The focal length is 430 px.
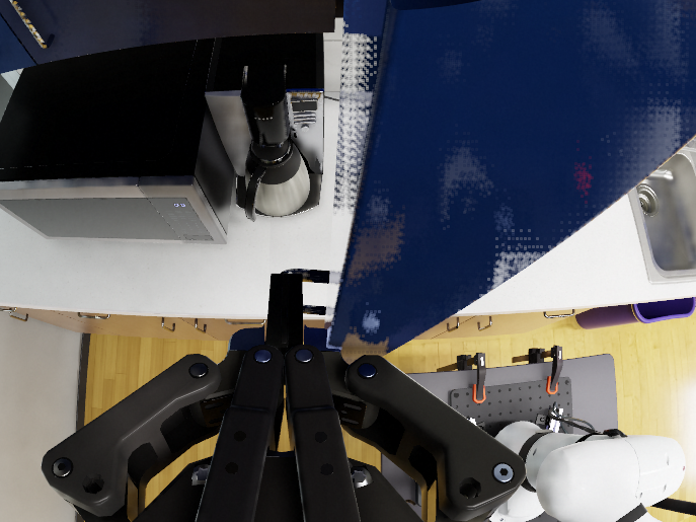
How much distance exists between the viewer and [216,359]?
174.2cm

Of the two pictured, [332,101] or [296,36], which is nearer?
[296,36]

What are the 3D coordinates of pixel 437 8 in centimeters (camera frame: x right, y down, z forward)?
(0.4, -1.0, 1.5)

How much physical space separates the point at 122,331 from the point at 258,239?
913 mm

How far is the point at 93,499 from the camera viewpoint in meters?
0.078

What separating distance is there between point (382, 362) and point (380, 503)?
4.2 cm

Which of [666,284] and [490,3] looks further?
[666,284]

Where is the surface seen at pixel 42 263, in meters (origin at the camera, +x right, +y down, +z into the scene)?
(-0.807, 0.015, 0.941)

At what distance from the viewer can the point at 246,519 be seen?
0.079 metres

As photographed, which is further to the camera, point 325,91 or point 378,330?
point 325,91

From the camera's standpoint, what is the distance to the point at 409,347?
181.7cm

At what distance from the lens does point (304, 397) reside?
0.111 metres

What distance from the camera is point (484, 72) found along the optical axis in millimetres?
18

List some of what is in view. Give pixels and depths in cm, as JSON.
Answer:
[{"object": "steel coffee carafe", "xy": [282, 195], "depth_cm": 92.5}]

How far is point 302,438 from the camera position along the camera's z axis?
0.097 meters

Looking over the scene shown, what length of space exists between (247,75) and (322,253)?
44.6 centimetres

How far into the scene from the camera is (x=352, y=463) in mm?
101

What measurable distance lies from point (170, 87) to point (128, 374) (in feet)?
4.653
